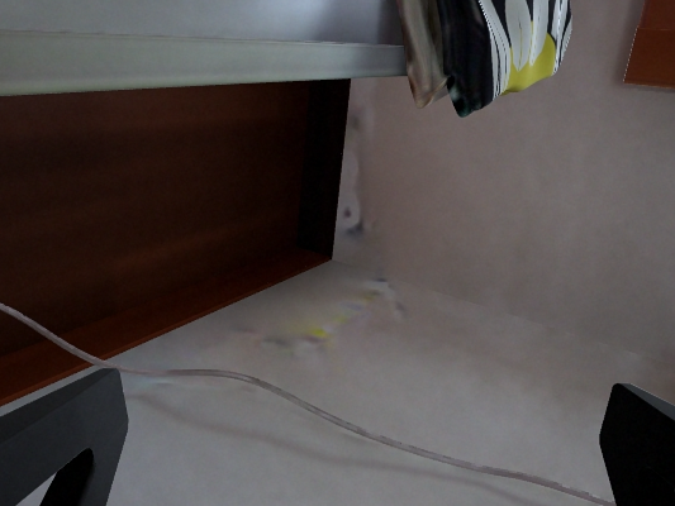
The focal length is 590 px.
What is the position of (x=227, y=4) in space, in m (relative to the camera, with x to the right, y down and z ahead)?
(-0.046, -0.104, 0.247)

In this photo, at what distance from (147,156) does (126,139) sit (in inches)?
2.45

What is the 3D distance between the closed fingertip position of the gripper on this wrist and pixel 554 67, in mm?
396

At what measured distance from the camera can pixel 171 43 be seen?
20.7 cm

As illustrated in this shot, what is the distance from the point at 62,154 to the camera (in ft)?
3.311

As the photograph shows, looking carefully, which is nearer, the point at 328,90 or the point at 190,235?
the point at 190,235

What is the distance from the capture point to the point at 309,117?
5.195ft

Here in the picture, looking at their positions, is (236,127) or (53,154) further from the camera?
(236,127)

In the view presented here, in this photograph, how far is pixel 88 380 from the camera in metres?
0.100

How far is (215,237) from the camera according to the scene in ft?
4.596

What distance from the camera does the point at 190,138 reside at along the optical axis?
4.103 ft

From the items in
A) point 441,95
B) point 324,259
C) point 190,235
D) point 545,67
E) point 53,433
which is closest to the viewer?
point 53,433

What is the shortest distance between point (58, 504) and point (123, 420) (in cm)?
1.9

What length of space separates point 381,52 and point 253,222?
1.202 m

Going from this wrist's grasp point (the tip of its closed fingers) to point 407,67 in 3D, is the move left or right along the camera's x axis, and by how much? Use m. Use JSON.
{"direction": "right", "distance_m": 0.037}

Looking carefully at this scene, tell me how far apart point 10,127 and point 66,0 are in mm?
853

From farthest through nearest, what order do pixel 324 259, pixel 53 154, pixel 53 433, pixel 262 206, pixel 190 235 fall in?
pixel 324 259 → pixel 262 206 → pixel 190 235 → pixel 53 154 → pixel 53 433

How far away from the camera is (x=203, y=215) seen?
4.412 ft

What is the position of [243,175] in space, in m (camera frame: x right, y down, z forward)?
(-0.225, -0.187, 1.429)

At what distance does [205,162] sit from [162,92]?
0.195m

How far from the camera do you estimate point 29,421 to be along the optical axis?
81 mm

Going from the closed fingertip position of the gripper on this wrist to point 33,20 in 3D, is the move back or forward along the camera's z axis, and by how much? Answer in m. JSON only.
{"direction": "forward", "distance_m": 0.070}

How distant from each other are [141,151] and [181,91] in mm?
152

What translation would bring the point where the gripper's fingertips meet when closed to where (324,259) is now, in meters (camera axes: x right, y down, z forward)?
(-0.040, -0.009, 1.519)

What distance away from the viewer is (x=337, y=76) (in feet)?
0.989

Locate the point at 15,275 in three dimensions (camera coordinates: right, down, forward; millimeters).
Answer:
(-537, 37, 993)
